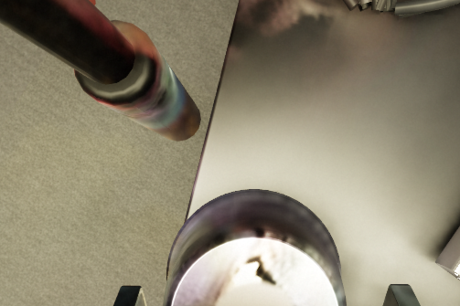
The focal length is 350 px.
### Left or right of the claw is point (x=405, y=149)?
Pretty sure it's right.

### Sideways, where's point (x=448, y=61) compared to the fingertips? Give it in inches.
Approximately 3.4 inches right.

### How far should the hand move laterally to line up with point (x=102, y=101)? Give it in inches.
Should be 2.2 inches left.

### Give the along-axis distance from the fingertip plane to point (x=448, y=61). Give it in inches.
It's 2.7 inches.

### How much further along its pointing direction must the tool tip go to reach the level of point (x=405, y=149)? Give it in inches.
About 1.8 inches, forward only.

